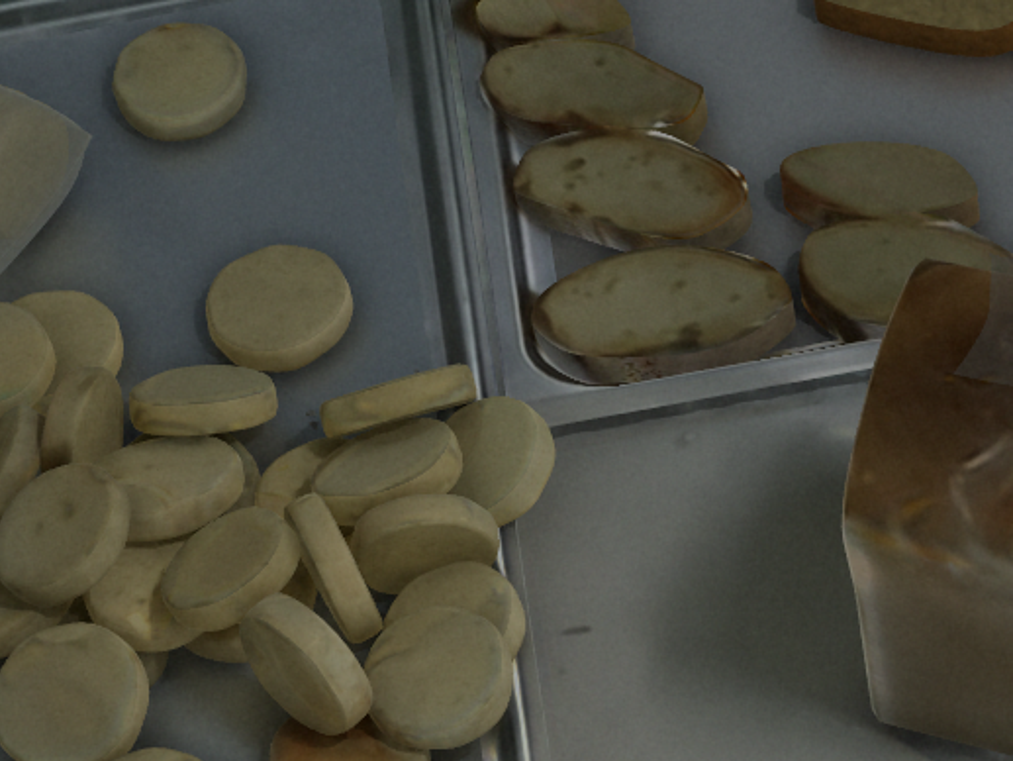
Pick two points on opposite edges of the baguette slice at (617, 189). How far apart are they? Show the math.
Physical size ≈ 8.5 cm
Edge pixels: (513, 189), (748, 189)
Apparent size = 748 − 513 = 235 px
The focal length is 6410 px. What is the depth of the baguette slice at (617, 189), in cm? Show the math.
Distance = focal length × physical size ÷ apparent size = 6410 × 8.5 ÷ 235 = 231.9 cm
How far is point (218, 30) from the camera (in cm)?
240.6
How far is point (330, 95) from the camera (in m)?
2.39
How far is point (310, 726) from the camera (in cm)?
218.8
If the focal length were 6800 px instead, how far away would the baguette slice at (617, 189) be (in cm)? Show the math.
Distance = focal length × physical size ÷ apparent size = 6800 × 8.5 ÷ 235 = 246.0 cm
